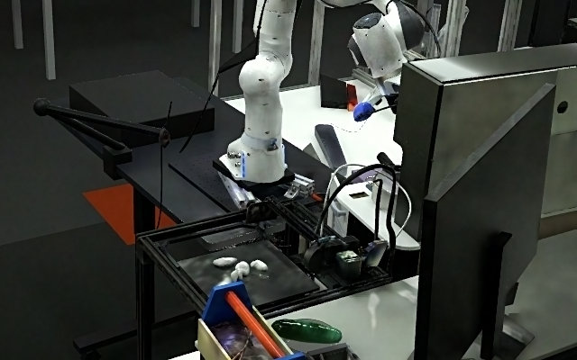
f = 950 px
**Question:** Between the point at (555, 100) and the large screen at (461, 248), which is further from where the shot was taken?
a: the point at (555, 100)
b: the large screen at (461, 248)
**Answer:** a: the point at (555, 100)

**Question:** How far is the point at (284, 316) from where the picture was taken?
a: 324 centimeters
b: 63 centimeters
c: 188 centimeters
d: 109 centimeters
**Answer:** c: 188 centimeters

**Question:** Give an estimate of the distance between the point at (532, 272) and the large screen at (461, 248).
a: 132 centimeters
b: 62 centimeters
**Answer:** b: 62 centimeters

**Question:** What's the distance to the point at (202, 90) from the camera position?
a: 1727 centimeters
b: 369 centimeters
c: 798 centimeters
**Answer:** b: 369 centimeters

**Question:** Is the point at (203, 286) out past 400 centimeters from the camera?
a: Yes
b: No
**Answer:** b: No

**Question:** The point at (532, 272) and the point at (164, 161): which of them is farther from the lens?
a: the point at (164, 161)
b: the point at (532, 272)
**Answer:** a: the point at (164, 161)

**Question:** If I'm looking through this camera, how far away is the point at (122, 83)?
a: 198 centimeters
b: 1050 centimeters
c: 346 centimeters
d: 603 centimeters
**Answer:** c: 346 centimeters

